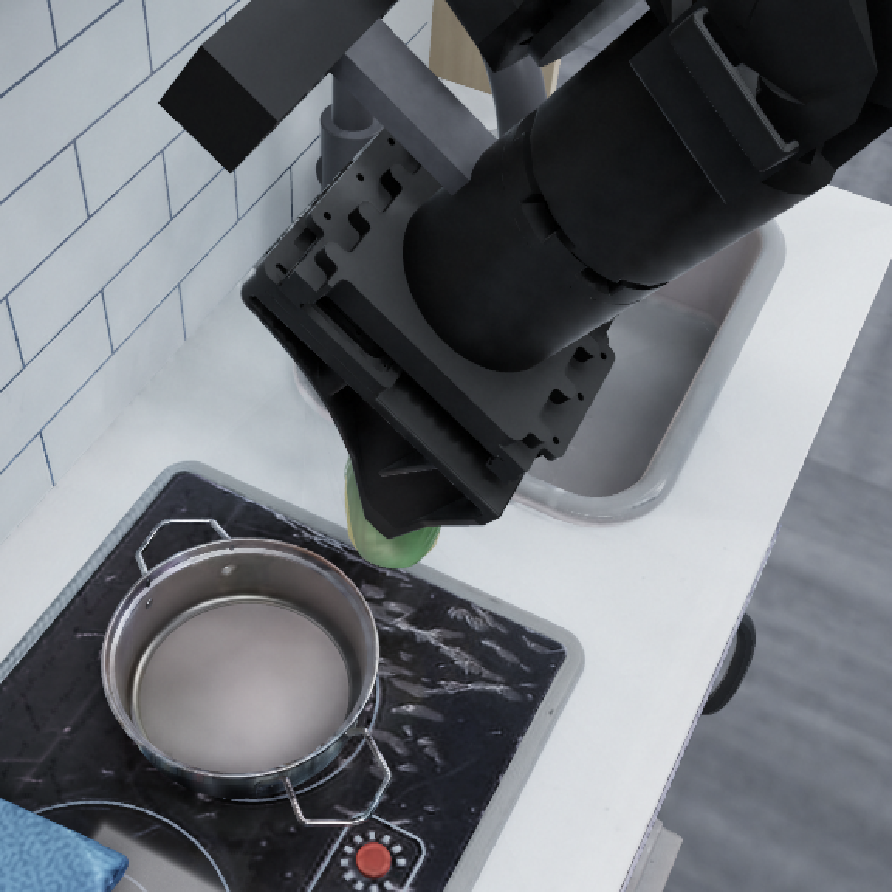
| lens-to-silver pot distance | 20.0 in |
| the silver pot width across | 3.9 in |
